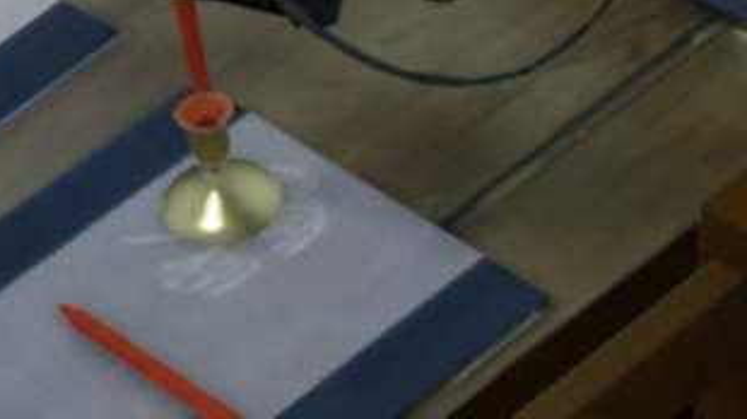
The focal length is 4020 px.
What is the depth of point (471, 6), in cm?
244.6
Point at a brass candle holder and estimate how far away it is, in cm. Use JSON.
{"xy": [237, 213], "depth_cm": 230.8}
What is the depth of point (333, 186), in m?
2.329
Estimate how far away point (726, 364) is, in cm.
202.2
